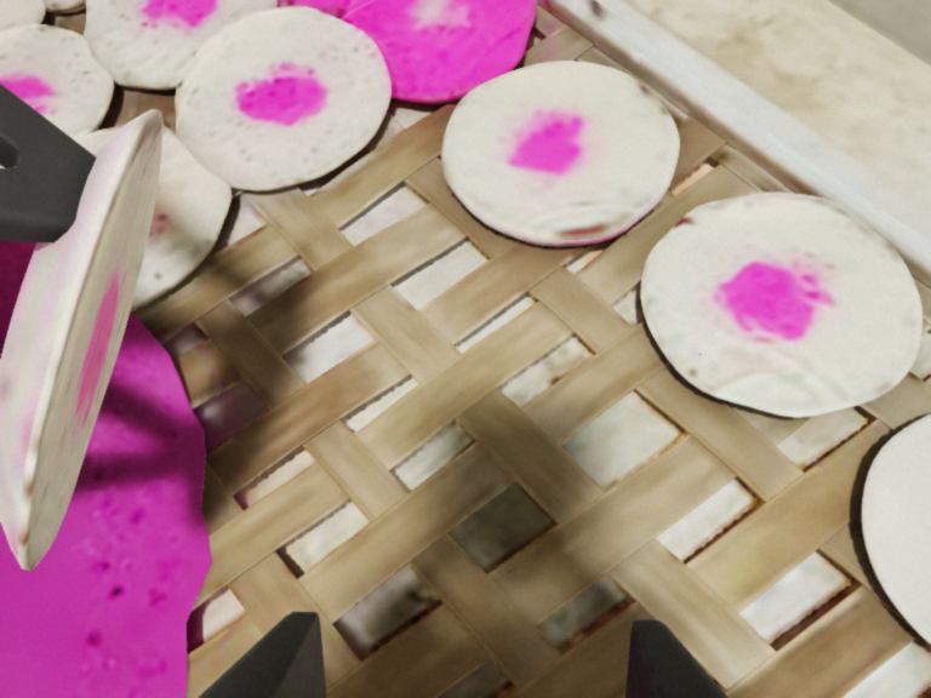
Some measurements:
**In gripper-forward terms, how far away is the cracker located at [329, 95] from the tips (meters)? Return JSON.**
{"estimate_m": 0.305}

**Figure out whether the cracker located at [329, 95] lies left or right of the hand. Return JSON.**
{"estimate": "left"}

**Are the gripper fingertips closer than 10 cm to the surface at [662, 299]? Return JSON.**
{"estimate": false}

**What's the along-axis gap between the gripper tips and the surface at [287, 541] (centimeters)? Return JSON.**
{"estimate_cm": 16.6}

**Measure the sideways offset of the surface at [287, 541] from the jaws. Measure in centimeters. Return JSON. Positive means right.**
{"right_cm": -6.1}

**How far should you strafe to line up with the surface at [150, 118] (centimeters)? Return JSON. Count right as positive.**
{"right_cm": -5.9}

